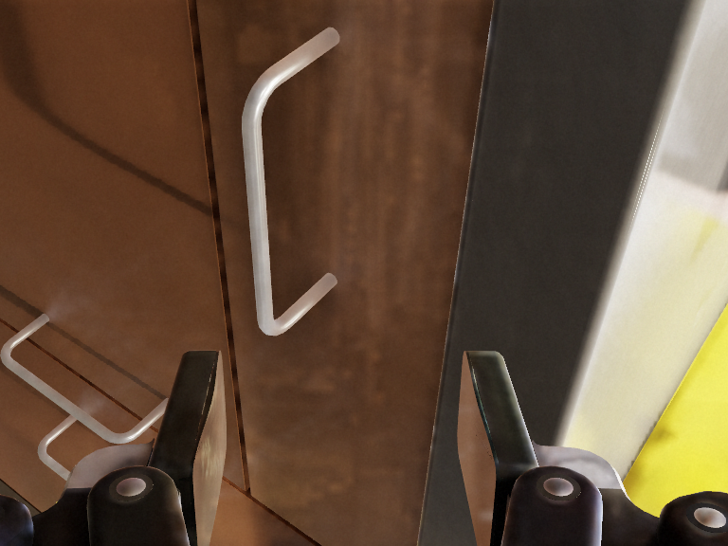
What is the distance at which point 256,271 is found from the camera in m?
0.28

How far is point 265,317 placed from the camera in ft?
0.96

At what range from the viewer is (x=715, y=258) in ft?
1.21

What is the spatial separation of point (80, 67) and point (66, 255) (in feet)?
0.43

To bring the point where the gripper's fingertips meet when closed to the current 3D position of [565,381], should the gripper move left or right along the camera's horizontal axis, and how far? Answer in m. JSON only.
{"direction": "right", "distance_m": 0.055}

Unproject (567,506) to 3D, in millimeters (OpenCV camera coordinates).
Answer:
(26, 30, 121)

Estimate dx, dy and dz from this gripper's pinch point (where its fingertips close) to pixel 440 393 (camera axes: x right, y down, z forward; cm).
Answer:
(2.7, 1.4, 10.4)

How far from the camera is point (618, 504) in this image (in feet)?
0.43

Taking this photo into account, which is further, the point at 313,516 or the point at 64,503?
the point at 313,516

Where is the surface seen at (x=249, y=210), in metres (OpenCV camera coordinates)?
(-0.032, -0.018, 0.261)

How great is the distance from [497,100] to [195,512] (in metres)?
0.11

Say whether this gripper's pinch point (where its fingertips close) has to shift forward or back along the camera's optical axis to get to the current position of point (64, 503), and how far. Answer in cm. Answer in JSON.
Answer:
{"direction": "back", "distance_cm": 4.3}

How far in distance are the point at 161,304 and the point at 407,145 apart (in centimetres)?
19.3

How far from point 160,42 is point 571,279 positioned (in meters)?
0.16

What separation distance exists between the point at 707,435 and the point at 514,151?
13.77 inches

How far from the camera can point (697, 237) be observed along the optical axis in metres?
0.29

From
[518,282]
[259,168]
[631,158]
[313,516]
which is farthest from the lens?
[313,516]

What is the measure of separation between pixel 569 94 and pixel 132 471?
0.11 meters

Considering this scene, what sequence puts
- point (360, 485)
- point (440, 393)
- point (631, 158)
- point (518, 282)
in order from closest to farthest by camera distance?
point (631, 158)
point (518, 282)
point (440, 393)
point (360, 485)

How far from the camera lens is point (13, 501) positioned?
4.73 inches

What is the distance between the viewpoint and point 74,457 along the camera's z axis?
0.64 m

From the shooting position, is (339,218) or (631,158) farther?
(339,218)

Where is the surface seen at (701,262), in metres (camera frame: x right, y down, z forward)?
(0.121, -0.004, 0.337)

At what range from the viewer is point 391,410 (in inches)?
13.78

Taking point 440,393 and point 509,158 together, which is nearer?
point 509,158

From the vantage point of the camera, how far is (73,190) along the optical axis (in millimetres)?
404

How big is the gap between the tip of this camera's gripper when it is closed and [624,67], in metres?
0.08
